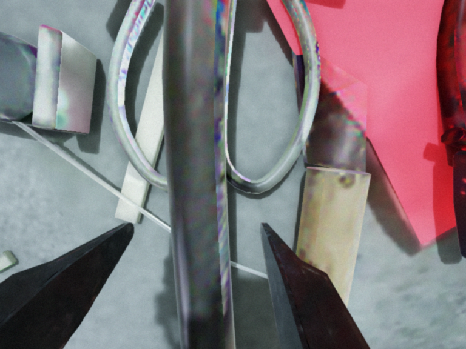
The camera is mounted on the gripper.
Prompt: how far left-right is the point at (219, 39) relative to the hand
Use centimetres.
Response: Right by 1.2 centimetres

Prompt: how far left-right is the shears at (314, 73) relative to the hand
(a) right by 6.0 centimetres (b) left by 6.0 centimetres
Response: (a)

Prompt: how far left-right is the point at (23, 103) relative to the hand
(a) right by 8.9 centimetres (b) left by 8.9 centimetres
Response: (b)

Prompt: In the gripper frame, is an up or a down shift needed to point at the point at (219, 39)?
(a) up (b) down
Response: (a)

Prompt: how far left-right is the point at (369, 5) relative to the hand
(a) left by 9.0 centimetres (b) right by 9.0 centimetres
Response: (b)

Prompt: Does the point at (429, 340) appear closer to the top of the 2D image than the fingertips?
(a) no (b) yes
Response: (a)

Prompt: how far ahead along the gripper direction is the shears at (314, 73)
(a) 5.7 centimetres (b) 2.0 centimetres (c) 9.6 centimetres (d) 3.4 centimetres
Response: (d)

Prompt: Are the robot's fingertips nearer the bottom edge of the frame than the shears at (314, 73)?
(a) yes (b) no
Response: (a)

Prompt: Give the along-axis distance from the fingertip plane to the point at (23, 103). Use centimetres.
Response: 2.4 centimetres

